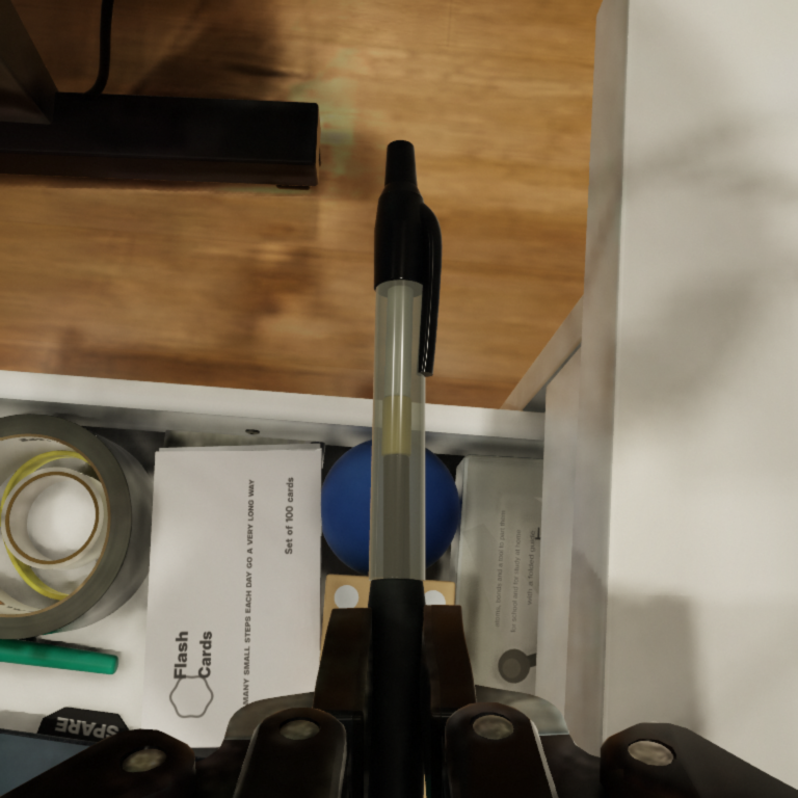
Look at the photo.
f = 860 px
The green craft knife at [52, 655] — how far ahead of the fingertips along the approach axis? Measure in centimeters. Still 22.8 cm.
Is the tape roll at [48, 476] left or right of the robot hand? Left, no doubt.
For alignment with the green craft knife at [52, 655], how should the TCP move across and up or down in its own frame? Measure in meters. It's 0.161 m left and 0.117 m down in the gripper's frame.
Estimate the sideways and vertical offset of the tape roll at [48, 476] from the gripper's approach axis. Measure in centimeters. To line the gripper up with the tape roll at [48, 476] in its own frame, it should move 16.6 cm left and 3.8 cm down.
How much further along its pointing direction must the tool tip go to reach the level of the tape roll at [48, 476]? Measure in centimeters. 25.1 cm in the pointing direction.
